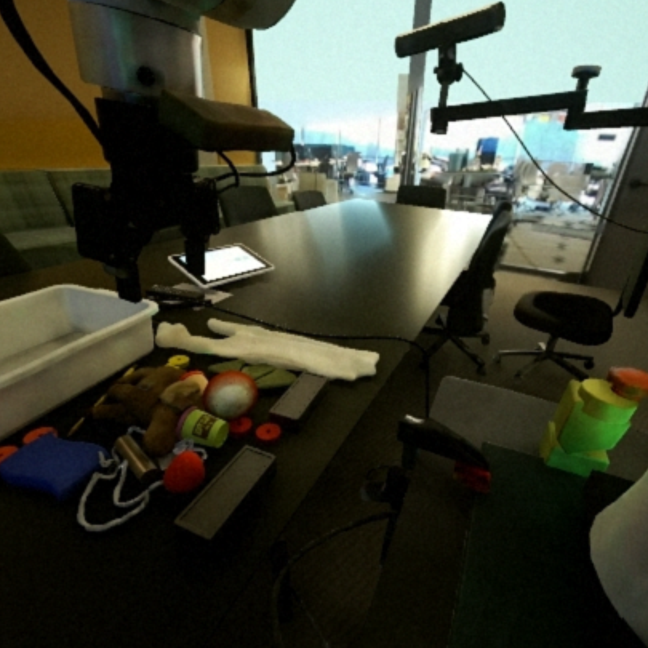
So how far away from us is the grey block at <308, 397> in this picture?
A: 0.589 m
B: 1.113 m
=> A
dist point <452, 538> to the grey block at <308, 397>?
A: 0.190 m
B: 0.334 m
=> B
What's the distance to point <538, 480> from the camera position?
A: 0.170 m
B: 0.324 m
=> B
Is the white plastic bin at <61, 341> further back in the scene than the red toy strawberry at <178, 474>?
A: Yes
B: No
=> A
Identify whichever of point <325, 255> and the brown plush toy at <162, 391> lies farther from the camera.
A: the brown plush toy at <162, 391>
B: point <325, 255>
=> B
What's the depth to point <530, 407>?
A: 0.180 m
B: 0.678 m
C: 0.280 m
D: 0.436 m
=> D
